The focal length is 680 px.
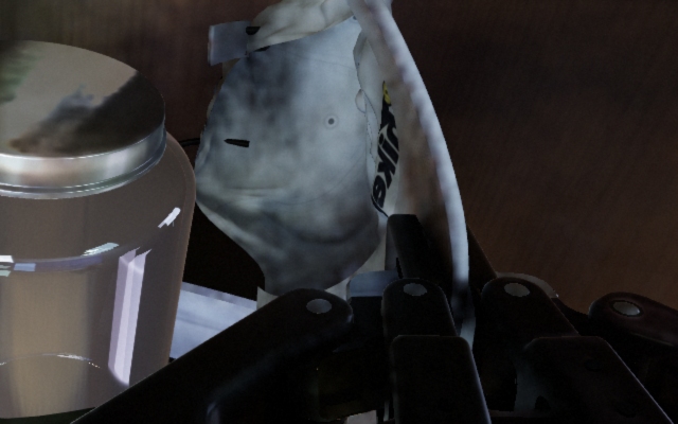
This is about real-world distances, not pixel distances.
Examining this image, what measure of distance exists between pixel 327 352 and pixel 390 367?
0.01 m

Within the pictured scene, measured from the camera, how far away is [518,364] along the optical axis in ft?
0.36

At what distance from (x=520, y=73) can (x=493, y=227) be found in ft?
0.23

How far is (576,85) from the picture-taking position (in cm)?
26.8

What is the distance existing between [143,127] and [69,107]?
0.02 meters

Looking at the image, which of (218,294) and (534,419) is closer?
(534,419)

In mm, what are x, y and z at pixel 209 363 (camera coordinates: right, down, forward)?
(-19, 23, 101)

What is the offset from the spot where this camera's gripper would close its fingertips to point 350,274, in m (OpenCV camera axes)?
(-0.016, 0.017, 0.123)

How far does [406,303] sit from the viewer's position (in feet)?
0.39

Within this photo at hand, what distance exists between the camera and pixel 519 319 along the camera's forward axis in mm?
116

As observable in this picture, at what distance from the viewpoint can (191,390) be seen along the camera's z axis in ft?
0.31

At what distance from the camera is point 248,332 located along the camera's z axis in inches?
4.32

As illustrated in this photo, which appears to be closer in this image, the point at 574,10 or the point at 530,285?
the point at 530,285

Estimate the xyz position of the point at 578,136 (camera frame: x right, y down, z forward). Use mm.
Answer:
(95, -30, 268)

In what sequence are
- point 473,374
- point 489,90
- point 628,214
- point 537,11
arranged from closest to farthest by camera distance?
point 473,374 → point 628,214 → point 537,11 → point 489,90

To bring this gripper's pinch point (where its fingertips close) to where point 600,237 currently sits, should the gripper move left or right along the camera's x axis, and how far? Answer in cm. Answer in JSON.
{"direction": "right", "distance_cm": 8.0}

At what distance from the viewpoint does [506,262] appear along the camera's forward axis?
1.012ft

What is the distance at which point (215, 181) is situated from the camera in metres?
0.36

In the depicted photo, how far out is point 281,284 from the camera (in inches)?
11.46

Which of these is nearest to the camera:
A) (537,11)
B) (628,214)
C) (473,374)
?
(473,374)

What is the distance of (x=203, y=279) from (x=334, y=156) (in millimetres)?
109

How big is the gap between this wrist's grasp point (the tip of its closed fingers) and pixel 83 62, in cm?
12.5

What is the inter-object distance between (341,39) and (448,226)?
0.22 metres

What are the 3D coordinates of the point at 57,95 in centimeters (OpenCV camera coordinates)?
(-8.1, -3.3, 19.4)

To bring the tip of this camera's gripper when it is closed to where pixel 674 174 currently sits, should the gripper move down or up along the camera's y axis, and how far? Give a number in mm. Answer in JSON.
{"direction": "up", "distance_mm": 23}

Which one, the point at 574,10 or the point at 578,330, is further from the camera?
the point at 574,10

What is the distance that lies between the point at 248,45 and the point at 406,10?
109mm
